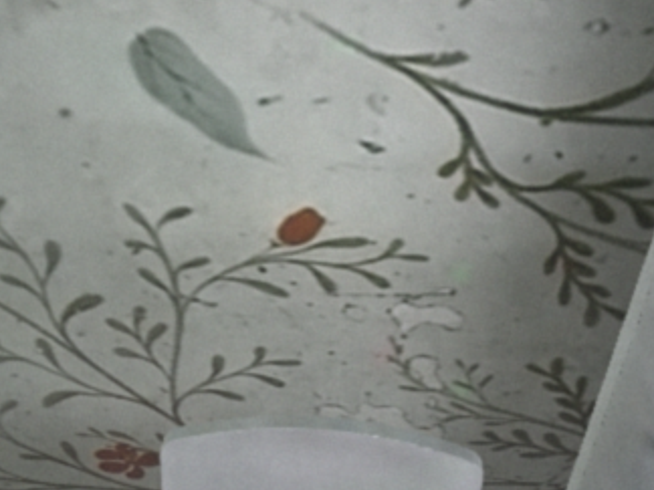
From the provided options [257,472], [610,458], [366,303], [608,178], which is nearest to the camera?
[257,472]

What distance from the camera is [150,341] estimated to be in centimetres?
19.4

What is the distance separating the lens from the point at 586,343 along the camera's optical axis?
0.616ft

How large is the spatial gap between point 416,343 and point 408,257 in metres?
0.025

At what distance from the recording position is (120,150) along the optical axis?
15.9 centimetres

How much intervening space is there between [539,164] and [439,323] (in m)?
0.044

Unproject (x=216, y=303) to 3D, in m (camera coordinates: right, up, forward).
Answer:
(-0.023, -0.012, 0.185)

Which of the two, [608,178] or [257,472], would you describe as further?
[608,178]

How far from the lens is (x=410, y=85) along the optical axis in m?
0.147

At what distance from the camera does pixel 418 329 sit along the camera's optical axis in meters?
0.187

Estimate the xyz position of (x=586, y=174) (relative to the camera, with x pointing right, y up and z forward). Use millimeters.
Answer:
(45, 12, 158)

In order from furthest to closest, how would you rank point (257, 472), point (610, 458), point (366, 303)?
point (366, 303) → point (610, 458) → point (257, 472)

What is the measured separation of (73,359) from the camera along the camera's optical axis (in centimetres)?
19.9

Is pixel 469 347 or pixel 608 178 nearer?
pixel 608 178

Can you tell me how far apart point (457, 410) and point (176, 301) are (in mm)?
69

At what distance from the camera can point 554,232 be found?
16.7cm

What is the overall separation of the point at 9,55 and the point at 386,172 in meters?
0.066

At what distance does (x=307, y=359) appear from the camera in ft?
0.642

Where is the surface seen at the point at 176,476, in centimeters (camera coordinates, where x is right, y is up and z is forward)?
(-1.2, -1.8, 7.1)

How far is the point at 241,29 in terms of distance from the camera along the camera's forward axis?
0.142 meters

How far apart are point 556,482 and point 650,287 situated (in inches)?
4.87
